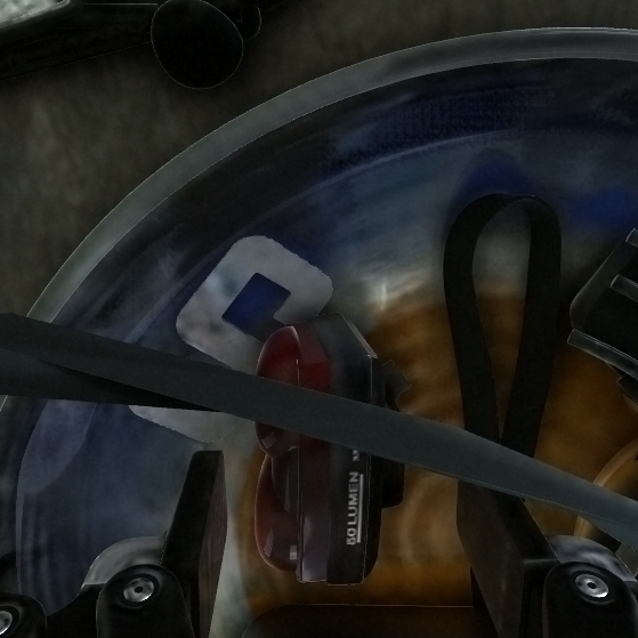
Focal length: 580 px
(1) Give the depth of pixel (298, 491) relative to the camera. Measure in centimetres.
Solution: 14.1 centimetres
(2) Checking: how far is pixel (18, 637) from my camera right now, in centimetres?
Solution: 7.9 centimetres
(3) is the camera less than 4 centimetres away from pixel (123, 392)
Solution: Yes
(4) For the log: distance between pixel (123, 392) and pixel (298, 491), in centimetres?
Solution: 12.2 centimetres
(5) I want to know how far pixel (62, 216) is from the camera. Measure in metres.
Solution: 0.163 metres
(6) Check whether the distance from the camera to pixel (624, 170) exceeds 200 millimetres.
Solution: No
